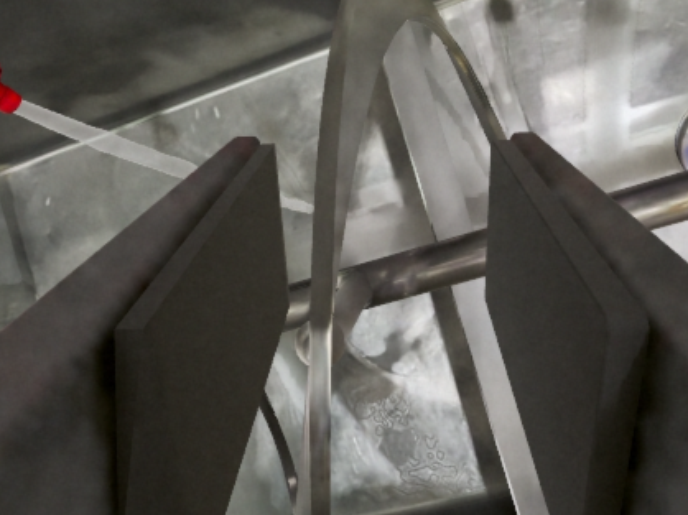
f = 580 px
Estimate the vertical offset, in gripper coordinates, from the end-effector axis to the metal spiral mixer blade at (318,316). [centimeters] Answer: down 8.2 cm
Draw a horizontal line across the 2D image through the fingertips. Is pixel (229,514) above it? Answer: no
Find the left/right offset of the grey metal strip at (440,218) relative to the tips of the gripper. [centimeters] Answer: right 3.9 cm
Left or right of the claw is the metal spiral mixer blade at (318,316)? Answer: left
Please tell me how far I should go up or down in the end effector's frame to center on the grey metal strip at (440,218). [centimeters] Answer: down 14.3 cm
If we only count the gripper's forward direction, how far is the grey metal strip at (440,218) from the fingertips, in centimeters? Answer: 34.9 cm
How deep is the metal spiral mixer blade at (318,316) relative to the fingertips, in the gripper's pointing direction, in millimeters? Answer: 104 mm
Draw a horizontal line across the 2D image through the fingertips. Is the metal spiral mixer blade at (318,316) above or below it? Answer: below
